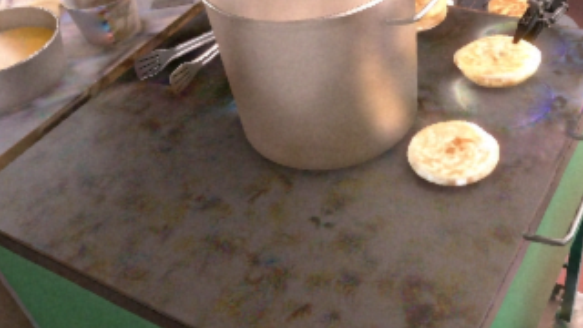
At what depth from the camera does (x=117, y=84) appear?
3.994 ft

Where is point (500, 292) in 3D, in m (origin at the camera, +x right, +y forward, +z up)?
(0.241, 0.788, -0.148)

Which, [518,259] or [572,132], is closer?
[518,259]

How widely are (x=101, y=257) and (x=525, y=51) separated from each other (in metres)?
0.69

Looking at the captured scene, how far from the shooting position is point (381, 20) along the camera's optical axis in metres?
0.83

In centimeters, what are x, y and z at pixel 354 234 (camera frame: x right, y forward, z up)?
(8.0, 87.8, -8.9)

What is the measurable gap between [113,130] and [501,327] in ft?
2.16

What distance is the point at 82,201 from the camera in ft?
3.31

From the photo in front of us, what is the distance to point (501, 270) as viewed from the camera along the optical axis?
79.8cm

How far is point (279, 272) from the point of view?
0.85 m

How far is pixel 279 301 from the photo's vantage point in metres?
0.82

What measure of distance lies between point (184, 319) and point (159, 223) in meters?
0.17

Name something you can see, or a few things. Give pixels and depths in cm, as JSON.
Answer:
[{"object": "big steel pot", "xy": [348, 90], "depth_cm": 87.6}, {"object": "pale pie", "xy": [523, 61], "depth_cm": 104.1}, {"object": "metal can", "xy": [97, 0], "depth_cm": 141.4}]

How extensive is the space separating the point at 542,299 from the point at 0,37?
1.10 meters

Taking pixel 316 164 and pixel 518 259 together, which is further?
pixel 316 164

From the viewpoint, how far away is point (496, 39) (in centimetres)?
109.2

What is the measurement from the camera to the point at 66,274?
3.102 ft

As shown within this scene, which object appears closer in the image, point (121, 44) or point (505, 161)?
point (505, 161)
